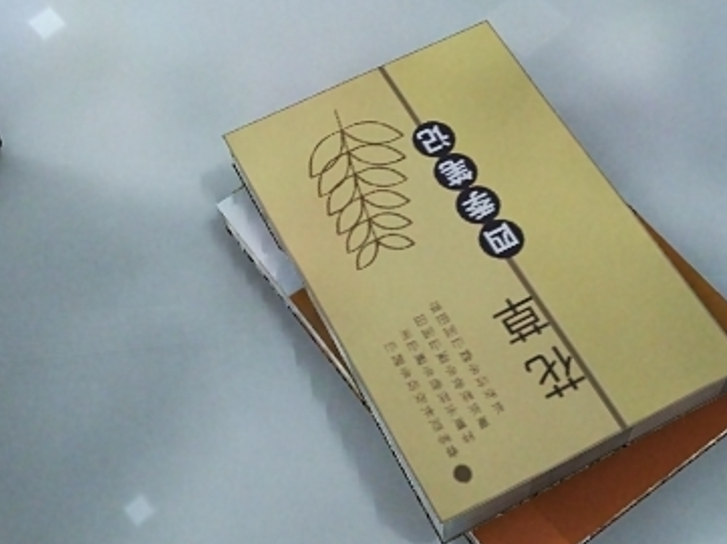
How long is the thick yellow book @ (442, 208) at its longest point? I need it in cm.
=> 20.5cm
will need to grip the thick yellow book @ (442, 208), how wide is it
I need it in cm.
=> 14.2cm
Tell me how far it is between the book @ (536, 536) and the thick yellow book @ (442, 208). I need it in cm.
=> 14.2cm
